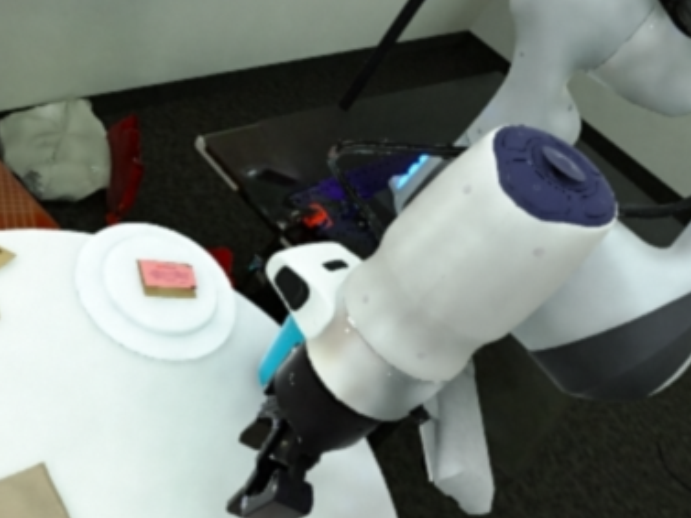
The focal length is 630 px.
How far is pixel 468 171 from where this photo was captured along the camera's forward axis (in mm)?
327

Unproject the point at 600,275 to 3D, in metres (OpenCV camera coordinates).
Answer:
(0.138, 0.008, 0.393)

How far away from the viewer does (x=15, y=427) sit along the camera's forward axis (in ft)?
1.594

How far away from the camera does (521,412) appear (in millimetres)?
896

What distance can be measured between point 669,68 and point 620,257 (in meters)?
0.421

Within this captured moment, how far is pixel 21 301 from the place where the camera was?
560 millimetres

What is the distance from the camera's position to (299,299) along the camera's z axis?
0.407 metres

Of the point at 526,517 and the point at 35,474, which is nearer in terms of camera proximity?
the point at 35,474

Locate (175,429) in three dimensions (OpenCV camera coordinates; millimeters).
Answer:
(-165, 159, 574)

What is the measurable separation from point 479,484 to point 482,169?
0.674ft

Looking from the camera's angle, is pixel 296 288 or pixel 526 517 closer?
pixel 296 288

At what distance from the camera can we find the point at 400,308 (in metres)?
0.354

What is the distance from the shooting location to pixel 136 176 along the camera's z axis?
1531 millimetres

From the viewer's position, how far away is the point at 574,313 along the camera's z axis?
1.298 feet

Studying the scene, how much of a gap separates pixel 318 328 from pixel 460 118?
3.835 ft

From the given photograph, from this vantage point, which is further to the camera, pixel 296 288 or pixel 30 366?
pixel 30 366

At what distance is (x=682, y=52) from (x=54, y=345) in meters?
0.692

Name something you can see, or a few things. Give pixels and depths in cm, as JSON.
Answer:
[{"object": "white plate", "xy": [178, 334], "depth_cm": 63.4}]
